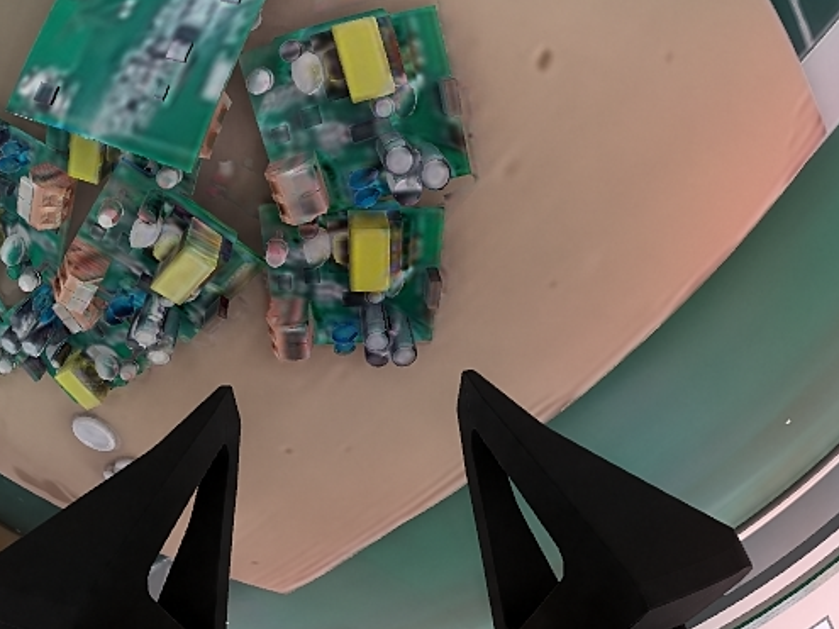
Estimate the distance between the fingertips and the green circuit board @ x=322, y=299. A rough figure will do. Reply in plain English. Straight-line range from the fingertips to the green circuit board @ x=322, y=299: 3 cm.
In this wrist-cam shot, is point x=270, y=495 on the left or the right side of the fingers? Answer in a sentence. Horizontally, point x=270, y=495 is offset from the gripper to the left.
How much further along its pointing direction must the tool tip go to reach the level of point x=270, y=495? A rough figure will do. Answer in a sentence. Projected onto the approach axis, the distance from the fingertips to point x=270, y=495 comes to 3 cm.
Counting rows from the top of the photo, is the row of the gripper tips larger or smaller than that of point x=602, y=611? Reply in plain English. The row number is smaller for the gripper tips.
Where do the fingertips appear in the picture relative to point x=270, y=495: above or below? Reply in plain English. In the picture, the fingertips are above point x=270, y=495.
